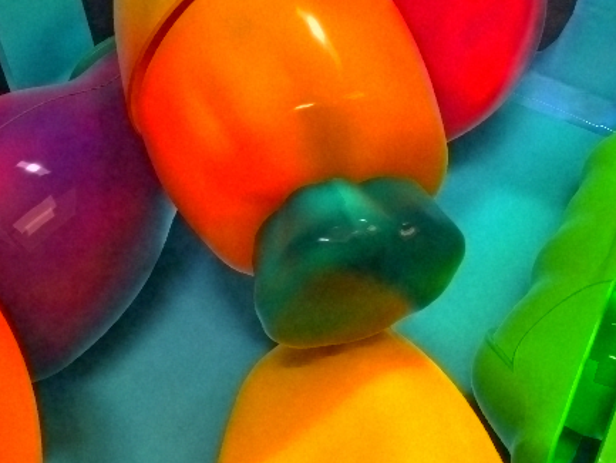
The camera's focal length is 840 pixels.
Looking at this photo, what's the depth of the orange carrot located at (312, 151) in centimeters? Leave out the unit.
8.7

Is the separation between pixel (243, 365) and the camera under 26 centimetres?
yes

Need depth of pixel (208, 339) from the camera. I need it in centimeters. Leave out the unit.
13.2

Tell me the distance between the camera and pixel (576, 335). I need it in centimeters. Leave out the unit.
10.6

